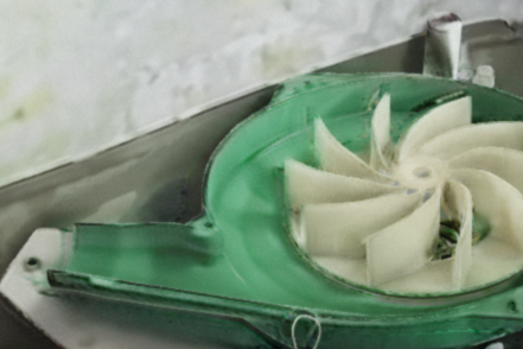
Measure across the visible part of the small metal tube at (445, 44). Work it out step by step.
Physical span ≈ 1.7 cm
Opposite edges: (425, 43), (459, 46)
Span in the image = sqrt((459 - 425)^2 + (46 - 43)^2) = 34 px
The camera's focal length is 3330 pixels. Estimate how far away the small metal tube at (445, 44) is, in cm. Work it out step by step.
Depth = focal length * physical span / span in the image = 3330 * 1.7 / 34 = 166.5 cm
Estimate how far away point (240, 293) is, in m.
1.538
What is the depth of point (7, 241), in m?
1.587
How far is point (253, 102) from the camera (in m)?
1.640
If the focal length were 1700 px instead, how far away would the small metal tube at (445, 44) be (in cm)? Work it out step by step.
Depth = focal length * physical span / span in the image = 1700 * 1.7 / 34 = 85.0 cm
